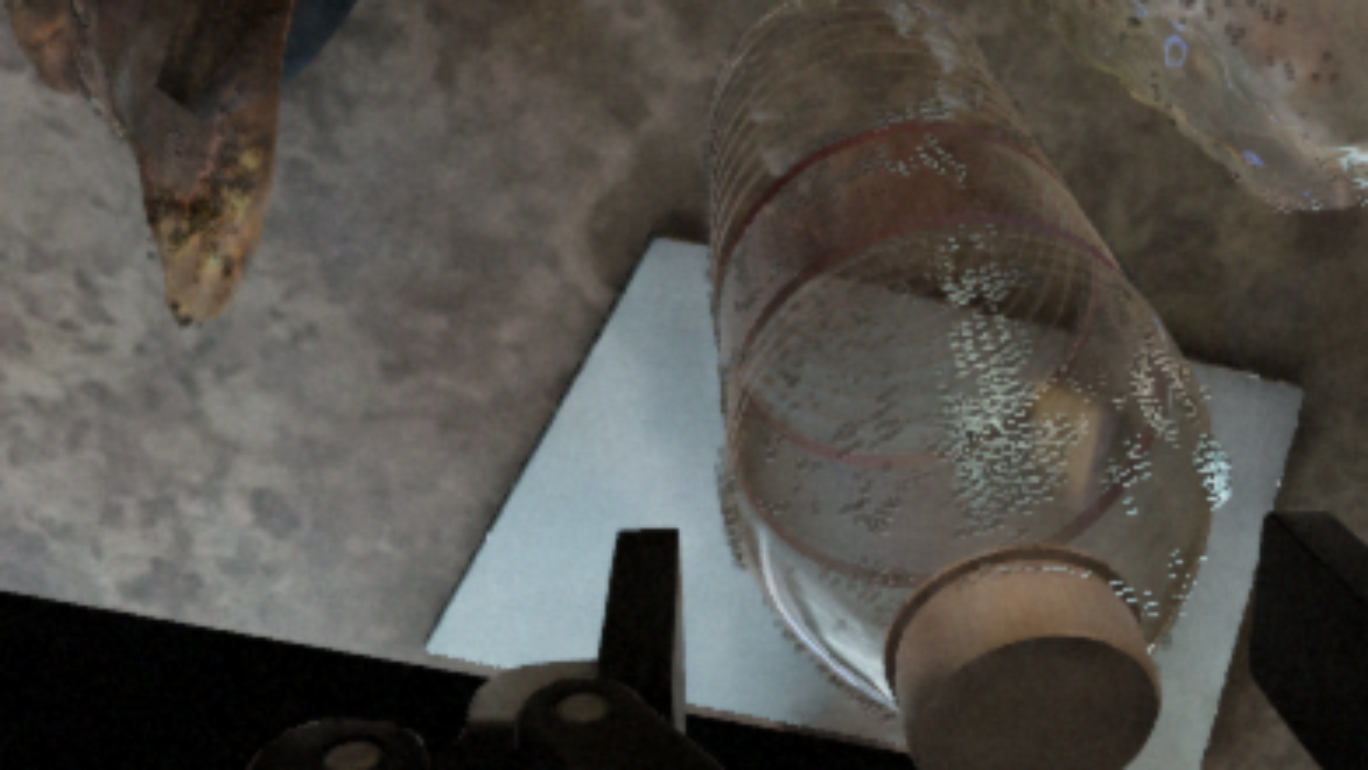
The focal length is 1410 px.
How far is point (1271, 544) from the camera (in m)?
0.159
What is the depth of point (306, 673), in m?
0.264
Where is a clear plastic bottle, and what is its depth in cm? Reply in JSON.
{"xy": [1016, 379], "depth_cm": 16.3}
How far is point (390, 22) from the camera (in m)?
0.311
